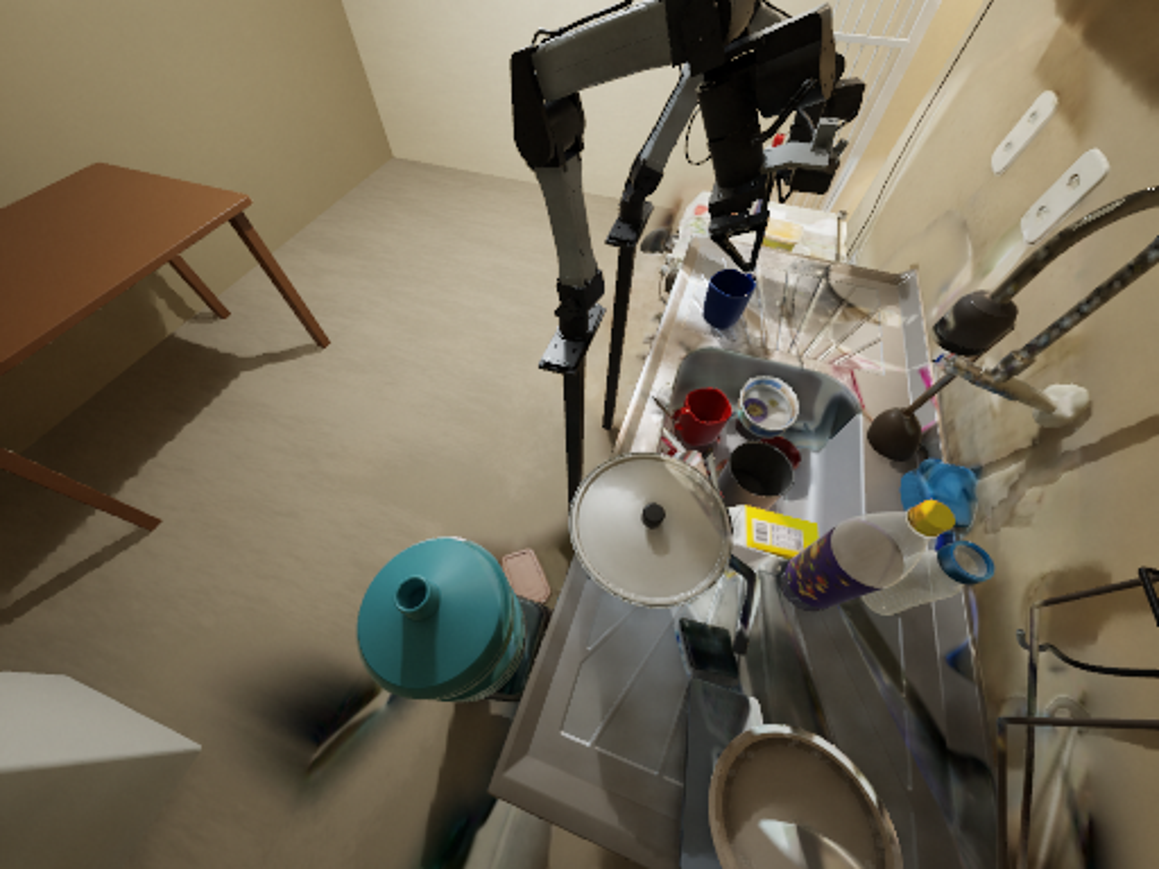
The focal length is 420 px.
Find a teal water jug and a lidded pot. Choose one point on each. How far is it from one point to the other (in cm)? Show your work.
Teal water jug: at (413, 650), depth ≈ 69.2 cm
Lidded pot: at (664, 501), depth ≈ 50.6 cm
Gap in the image plane ≈ 46.8 cm
Depth gap = 69.2 - 50.6 = 18.6 cm
Total distance = sqrt(gap in the image plane^2 + depth gap^2) = sqrt(46.8^2 + 18.6^2) = 50.4 cm
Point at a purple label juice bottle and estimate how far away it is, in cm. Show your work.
Pixel: (825, 564)
Opposite edges: (843, 520), (869, 592)
Span in pixels = sqrt((869 - 843)^2 + (592 - 520)^2) = 77 px
Actual span ≈ 8.4 cm
Distance from the camera = focal length * actual span / span in pixels = 420 * 8.4 / 77 = 45.8 cm
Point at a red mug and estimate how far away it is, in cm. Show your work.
Pixel: (702, 431)
Opposite edges: (684, 440), (721, 391)
Span in pixels = sqrt((721 - 684)^2 + (440 - 391)^2) = 61 px
Actual span ≈ 12.9 cm
Distance from the camera = focal length * actual span / span in pixels = 420 * 12.9 / 61 = 88.8 cm
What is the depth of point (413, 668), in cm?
68.8
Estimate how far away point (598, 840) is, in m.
0.464
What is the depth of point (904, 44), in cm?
164.1
